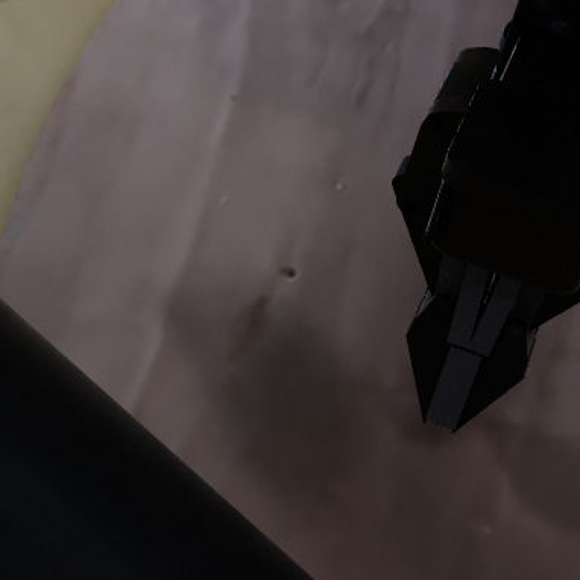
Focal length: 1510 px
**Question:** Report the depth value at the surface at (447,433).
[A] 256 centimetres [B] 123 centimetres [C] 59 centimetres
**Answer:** [C]

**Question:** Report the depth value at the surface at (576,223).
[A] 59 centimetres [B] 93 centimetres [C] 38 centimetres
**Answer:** [C]

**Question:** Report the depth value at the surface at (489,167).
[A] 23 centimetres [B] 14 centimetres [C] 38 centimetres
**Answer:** [C]

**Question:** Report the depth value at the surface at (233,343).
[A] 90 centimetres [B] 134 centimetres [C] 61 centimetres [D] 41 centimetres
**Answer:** [C]

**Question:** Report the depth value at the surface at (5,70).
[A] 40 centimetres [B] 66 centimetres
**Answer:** [B]

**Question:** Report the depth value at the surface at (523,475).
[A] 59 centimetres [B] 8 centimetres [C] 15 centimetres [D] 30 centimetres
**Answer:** [A]

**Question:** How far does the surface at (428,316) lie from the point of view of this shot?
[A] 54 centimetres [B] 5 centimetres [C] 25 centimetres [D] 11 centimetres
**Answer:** [A]

